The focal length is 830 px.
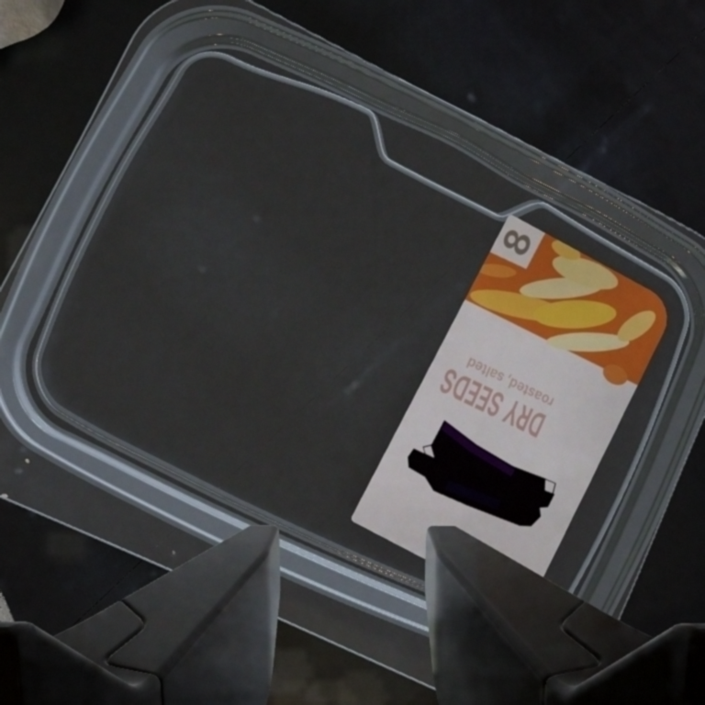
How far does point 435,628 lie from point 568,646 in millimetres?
34

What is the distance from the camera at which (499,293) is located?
21.3cm

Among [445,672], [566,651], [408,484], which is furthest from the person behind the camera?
[408,484]

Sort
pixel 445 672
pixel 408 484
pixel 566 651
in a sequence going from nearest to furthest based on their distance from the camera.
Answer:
1. pixel 566 651
2. pixel 445 672
3. pixel 408 484

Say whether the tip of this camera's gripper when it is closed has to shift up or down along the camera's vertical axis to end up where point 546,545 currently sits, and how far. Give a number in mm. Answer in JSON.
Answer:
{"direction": "down", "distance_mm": 19}

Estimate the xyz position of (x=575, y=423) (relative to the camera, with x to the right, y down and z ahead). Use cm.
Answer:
(5.7, 1.8, 21.4)

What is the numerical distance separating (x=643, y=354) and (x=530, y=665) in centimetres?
16.2

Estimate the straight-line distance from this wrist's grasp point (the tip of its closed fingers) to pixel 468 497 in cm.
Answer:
9.7

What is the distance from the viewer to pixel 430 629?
109mm

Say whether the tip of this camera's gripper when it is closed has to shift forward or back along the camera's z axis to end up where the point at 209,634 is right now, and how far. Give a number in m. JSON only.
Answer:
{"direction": "back", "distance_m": 0.040}

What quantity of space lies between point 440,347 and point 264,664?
0.397ft

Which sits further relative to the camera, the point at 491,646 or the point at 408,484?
the point at 408,484

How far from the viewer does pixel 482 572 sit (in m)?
0.09

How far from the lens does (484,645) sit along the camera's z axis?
82mm

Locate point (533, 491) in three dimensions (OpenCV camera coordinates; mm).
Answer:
(46, 36, 212)

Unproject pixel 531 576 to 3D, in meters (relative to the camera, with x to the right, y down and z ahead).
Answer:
(0.020, 0.025, 0.091)

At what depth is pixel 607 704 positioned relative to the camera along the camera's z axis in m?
0.05

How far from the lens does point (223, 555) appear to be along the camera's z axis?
99 mm

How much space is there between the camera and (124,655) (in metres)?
0.07

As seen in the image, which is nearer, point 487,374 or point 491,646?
point 491,646

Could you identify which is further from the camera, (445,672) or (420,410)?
(420,410)

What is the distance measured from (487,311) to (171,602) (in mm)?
145

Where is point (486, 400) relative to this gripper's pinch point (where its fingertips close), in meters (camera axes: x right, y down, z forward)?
(0.034, -0.018, 0.094)

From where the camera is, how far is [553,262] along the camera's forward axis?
21.5cm

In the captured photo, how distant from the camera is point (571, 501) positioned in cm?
21.3

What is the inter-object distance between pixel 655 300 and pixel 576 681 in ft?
0.56
